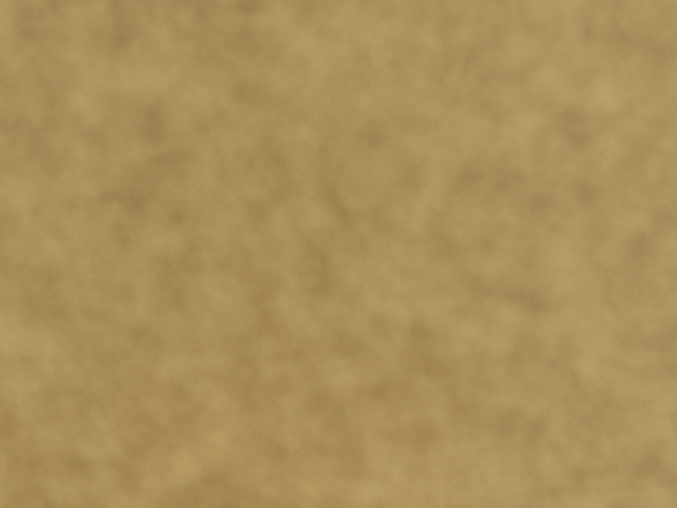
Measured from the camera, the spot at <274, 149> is 32 centimeters away.
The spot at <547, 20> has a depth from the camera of 30 centimeters.
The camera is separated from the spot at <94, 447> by 34 centimeters.
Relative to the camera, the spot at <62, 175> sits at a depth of 33 centimeters.
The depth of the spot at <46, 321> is 33 centimeters.
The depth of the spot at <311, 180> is 32 centimeters.
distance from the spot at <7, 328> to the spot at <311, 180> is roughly 5 centimeters
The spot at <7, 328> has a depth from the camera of 34 centimeters.
